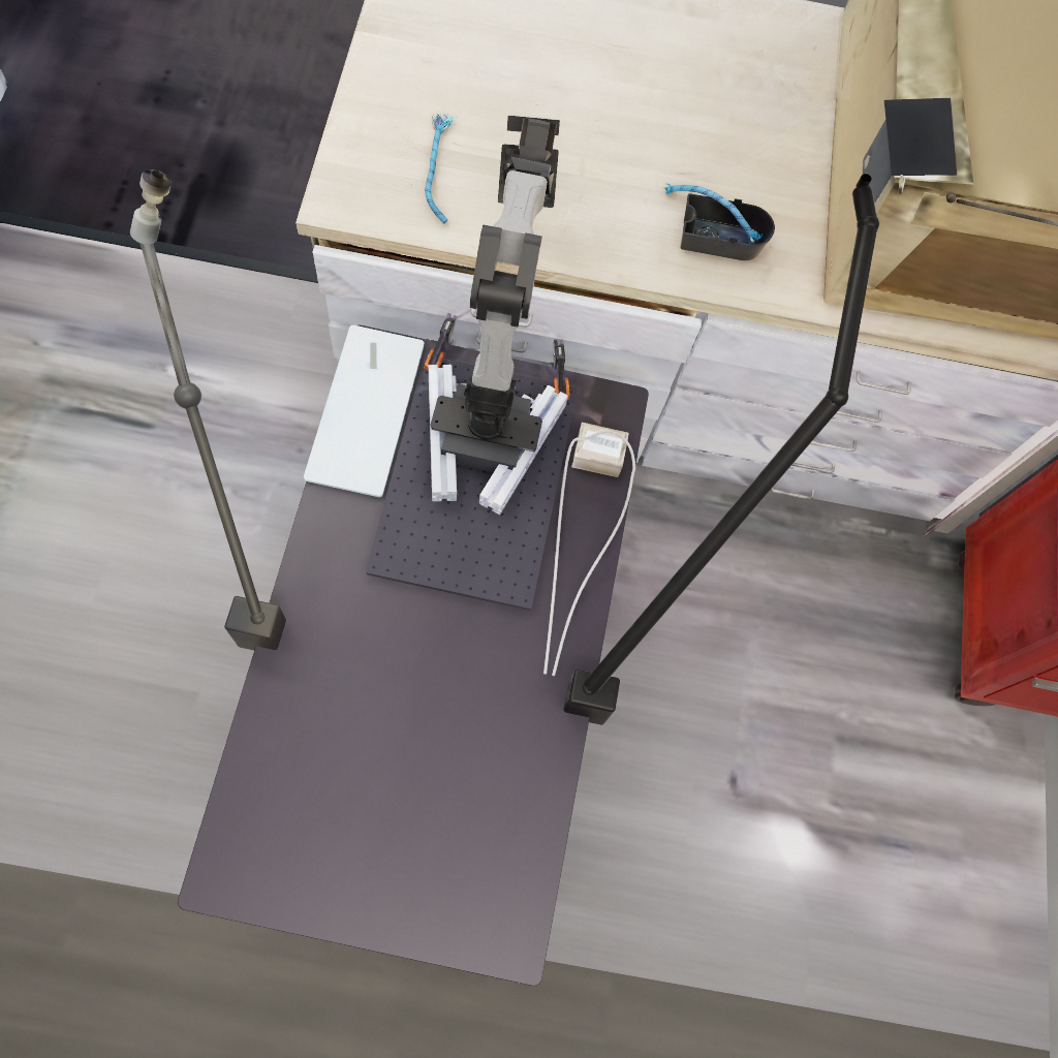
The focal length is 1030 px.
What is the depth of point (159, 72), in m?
3.11
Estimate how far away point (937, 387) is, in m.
2.08
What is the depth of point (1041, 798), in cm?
254.6
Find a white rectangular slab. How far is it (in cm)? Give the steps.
Position in the image: (344, 433)
Opposite edges: (326, 400), (402, 421)
Size in pixels = sqrt((402 - 326)^2 + (421 - 400)^2) = 79 px
Actual size ≈ 15.1 cm
Distance from the camera = focal length * actual size / size in pixels = 1030 * 15.1 / 79 = 196.9 cm
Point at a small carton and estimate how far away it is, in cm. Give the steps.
Position in the image: (609, 457)
Opposite edges: (575, 447), (623, 457)
Size in pixels = sqrt((623 - 575)^2 + (457 - 447)^2) = 49 px
Actual size ≈ 9.2 cm
Distance from the camera = focal length * actual size / size in pixels = 1030 * 9.2 / 49 = 193.4 cm
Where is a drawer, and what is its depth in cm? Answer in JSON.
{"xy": [872, 437], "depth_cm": 231.8}
